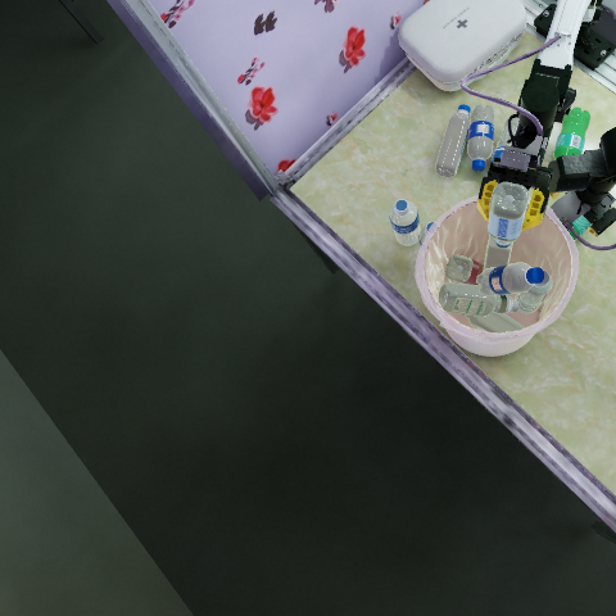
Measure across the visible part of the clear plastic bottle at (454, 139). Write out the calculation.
Physical size ≈ 16.8 cm
Endpoints: (443, 177), (463, 110)
Apparent size = √((463 − 443)² + (177 − 110)²) = 70 px
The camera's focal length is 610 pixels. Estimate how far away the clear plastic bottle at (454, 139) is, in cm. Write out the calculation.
Depth = focal length × physical size ÷ apparent size = 610 × 16.8 ÷ 70 = 146.4 cm
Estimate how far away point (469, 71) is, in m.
1.455
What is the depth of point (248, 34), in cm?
117.4
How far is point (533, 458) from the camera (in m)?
1.986
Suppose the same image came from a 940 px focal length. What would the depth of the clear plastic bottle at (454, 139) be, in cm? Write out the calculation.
Depth = focal length × physical size ÷ apparent size = 940 × 16.8 ÷ 70 = 225.6 cm
